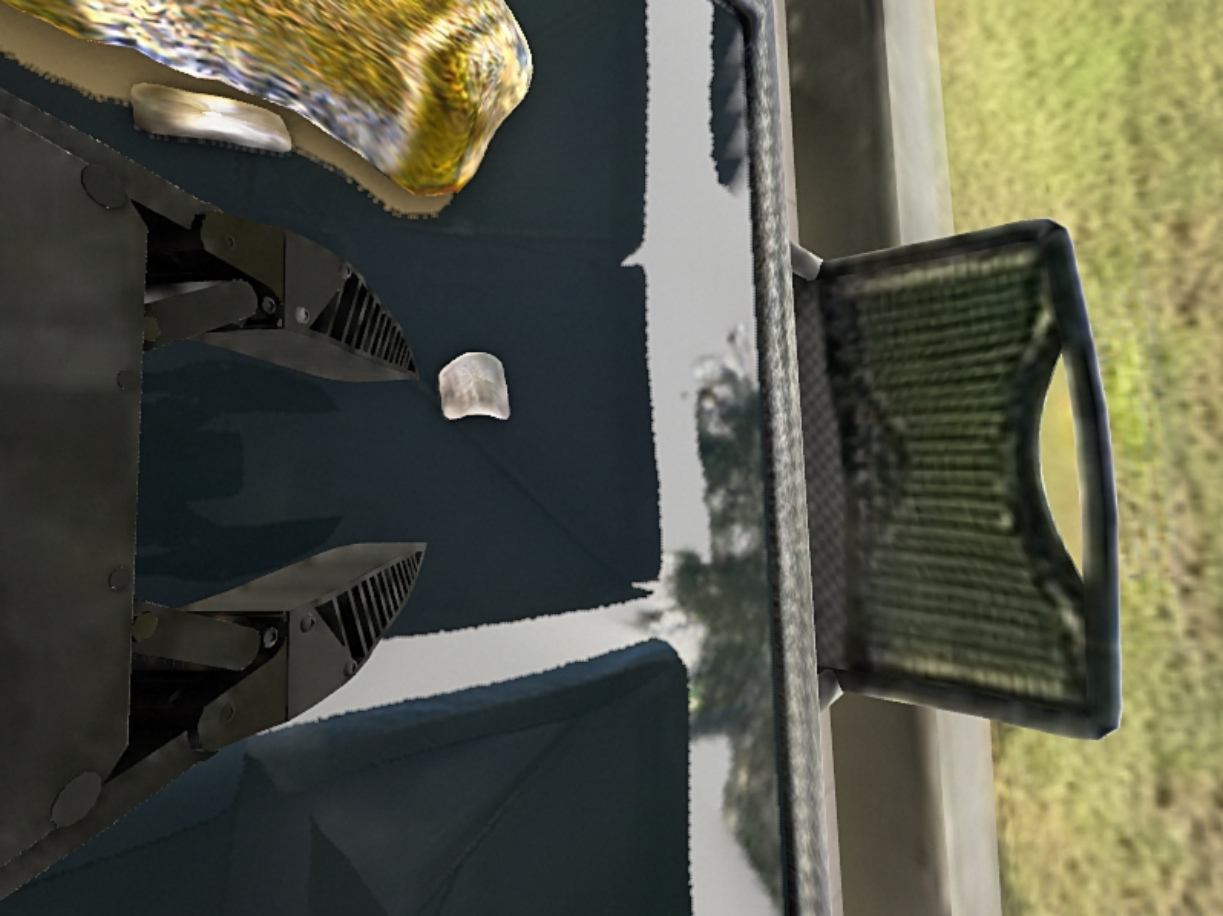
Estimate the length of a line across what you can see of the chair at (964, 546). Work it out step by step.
Actual span ≈ 46.8 cm
Edge pixels: (944, 237), (975, 716)
Span in pixels = √((975 − 944)² + (716 − 237)²) = 480 px
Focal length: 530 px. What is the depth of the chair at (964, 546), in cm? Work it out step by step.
Distance = focal length × actual span / span in pixels = 530 × 46.8 / 480 = 51.7 cm
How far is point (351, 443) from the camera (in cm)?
21.6
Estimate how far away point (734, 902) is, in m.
0.33
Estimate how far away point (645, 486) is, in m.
0.32
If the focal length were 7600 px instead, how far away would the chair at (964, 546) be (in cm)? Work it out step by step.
Distance = focal length × actual span / span in pixels = 7600 × 46.8 / 480 = 741.0 cm
